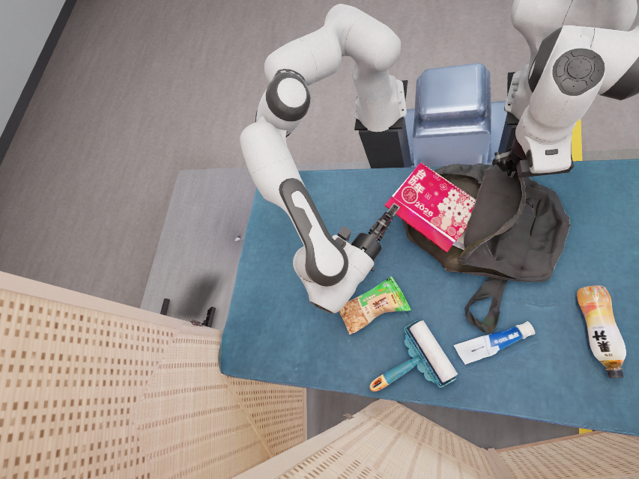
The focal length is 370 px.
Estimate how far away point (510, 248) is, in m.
0.968
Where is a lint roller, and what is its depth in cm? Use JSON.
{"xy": [431, 350], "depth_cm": 95.6}
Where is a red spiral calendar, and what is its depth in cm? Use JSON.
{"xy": [437, 205], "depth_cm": 101.2}
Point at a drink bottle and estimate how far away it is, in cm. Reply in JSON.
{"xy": [599, 314], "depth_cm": 86.6}
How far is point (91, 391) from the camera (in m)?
0.736
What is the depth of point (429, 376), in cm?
95.6
